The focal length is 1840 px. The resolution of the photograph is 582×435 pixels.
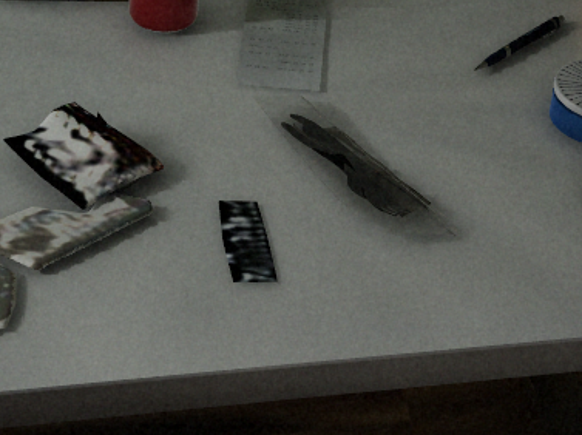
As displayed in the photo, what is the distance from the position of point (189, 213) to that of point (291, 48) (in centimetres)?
28.2

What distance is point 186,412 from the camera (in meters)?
2.409

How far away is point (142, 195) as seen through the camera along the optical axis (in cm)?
154.3

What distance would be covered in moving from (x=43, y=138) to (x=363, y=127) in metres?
0.290

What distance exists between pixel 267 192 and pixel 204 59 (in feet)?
0.704

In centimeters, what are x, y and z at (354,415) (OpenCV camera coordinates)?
(8.3, 26.2, 242.7)

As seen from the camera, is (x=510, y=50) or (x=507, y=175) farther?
(x=510, y=50)

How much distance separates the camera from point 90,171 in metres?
1.531

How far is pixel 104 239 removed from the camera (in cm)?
149.0

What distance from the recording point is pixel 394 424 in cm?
241.8

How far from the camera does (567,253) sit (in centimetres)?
152.1

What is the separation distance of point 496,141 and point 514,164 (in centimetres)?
3.7

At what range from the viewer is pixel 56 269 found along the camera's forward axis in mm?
1455

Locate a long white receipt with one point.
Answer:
[278,56]

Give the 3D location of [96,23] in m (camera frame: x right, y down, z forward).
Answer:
(-0.185, -0.184, 1.758)

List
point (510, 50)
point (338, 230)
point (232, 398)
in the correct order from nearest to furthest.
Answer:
point (232, 398) < point (338, 230) < point (510, 50)

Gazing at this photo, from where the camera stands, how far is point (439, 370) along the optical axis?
1418 millimetres
